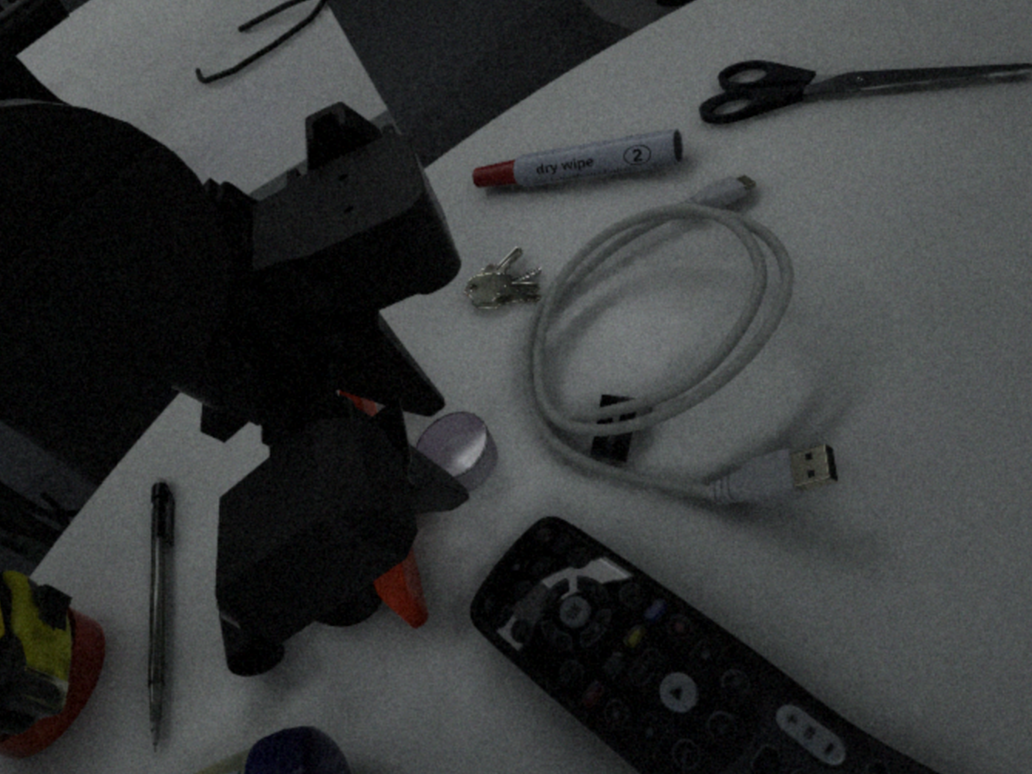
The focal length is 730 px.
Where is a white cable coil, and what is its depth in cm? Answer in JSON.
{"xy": [718, 190], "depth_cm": 35.3}
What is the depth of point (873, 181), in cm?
32.8
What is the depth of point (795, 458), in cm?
23.9
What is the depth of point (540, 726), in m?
0.24
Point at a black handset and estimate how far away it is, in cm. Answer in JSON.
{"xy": [630, 666], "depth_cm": 21.8}
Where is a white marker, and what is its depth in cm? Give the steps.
Pixel: (610, 159)
Edge pixels: (513, 173), (683, 145)
Apparent size = sqrt((683 - 513)**2 + (173 - 145)**2) = 172 px
Physical size ~ 9.6 cm
Depth = focal length * physical size / apparent size = 730 * 9.6 / 172 = 40.7 cm
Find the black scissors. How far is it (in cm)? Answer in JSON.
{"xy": [802, 82], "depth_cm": 38.5}
